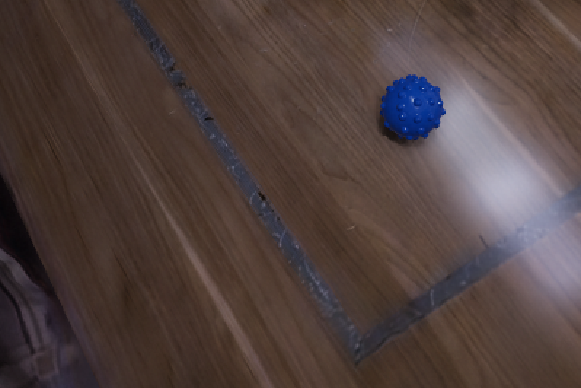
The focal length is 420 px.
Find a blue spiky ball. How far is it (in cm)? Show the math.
Location: (411, 95)
Endpoints: (385, 90), (439, 126)
Size in pixels = √((439 − 385)² + (126 − 90)²) = 65 px
True size ≈ 6.1 cm
Distance = focal length × true size / size in pixels = 420 × 6.1 / 65 = 39.4 cm
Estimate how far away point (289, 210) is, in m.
0.452
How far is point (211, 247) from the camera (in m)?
0.465
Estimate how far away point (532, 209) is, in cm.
39.8
